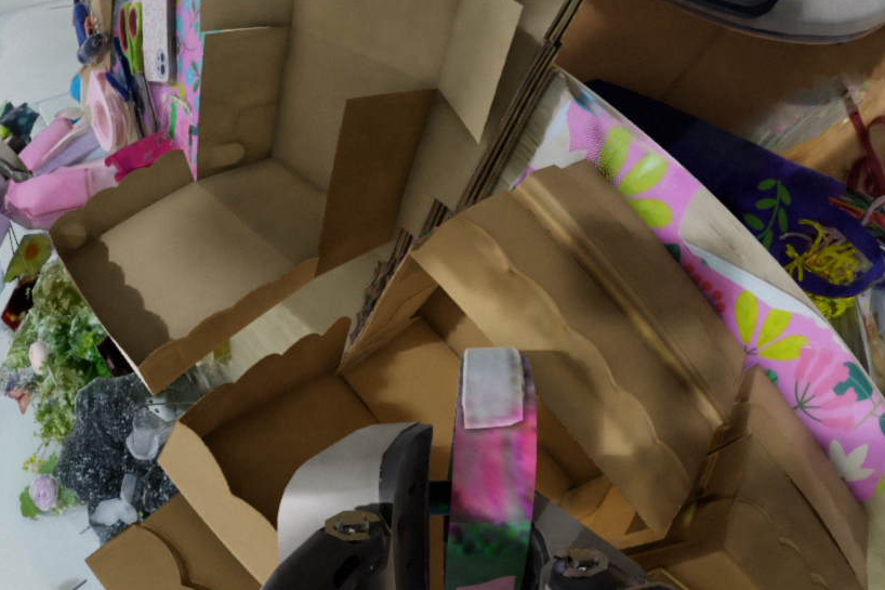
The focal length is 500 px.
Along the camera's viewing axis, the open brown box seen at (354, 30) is 260 millimeters out.
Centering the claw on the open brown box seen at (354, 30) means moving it 71 millimeters to the left and 205 millimeters up.
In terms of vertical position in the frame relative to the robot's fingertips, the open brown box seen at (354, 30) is further up.
